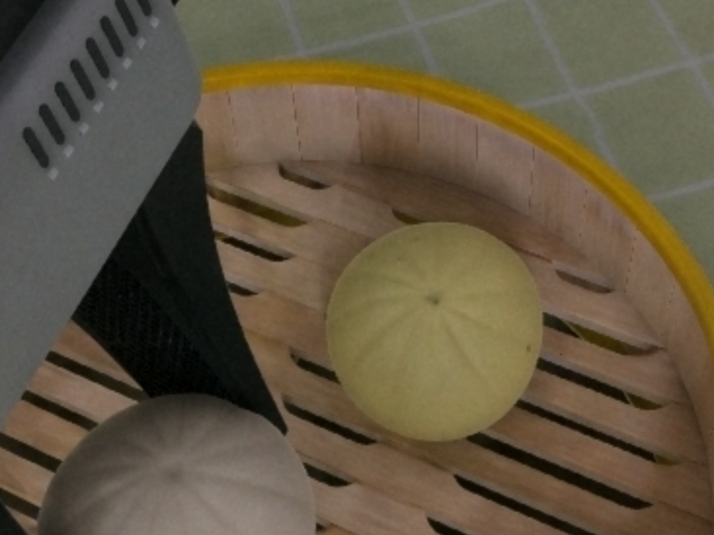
What's the depth to the yellow steamed bun at [398, 305]? Give it in inches. Roughly is fine. Leave out the unit. 13
Find the distance between pixel [172, 159] and the camera. Give it in inches. Roughly is fine. Leave out the unit. 9
quick q: pixel [90, 354] under 9.5 in from the cam? no
